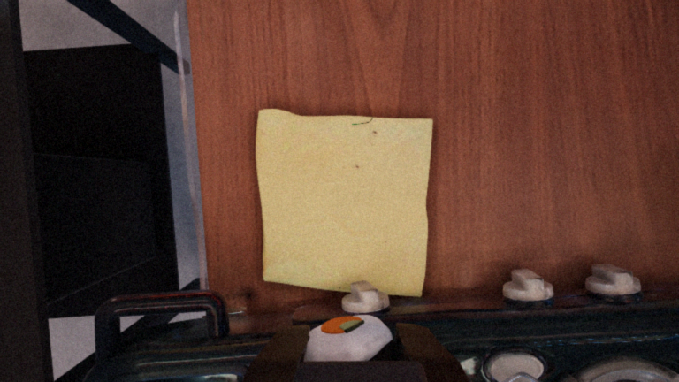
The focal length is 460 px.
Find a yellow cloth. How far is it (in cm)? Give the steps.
Location: (377, 227)
Opposite edges: (335, 290), (346, 116)
Span in pixels = sqrt((346 - 335)^2 + (290 - 116)^2) = 174 px
Real span ≈ 10.3 cm
Distance from the camera = focal length * real span / span in pixels = 460 * 10.3 / 174 = 27.2 cm
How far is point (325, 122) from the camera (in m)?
0.27
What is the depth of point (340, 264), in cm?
26.8
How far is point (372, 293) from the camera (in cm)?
24.3
